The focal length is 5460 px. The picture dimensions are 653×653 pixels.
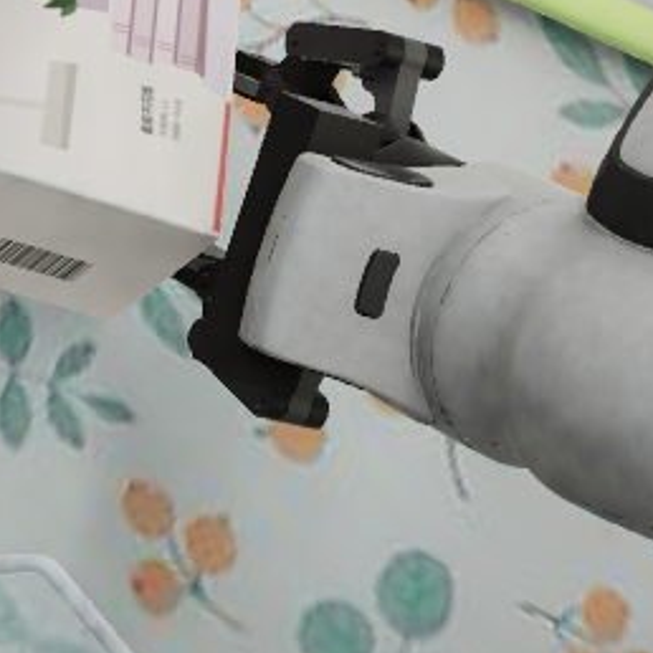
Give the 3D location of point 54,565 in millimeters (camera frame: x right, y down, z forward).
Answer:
(-90, 79, 1814)

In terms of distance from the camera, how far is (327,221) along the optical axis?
169.4cm

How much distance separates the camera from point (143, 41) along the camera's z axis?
6.060 ft

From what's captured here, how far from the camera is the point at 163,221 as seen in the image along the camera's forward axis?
182.5 centimetres

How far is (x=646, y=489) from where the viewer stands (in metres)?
1.622

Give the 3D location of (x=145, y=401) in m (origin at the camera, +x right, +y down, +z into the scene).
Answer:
(-0.065, 0.027, 1.968)

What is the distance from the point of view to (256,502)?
6.474 feet

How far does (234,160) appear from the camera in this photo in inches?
79.88

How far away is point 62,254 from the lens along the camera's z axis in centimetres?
185.4

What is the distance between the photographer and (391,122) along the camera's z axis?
5.911ft

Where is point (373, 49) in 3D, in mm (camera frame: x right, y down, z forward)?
(15, -92, 1804)

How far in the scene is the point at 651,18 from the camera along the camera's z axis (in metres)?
2.120
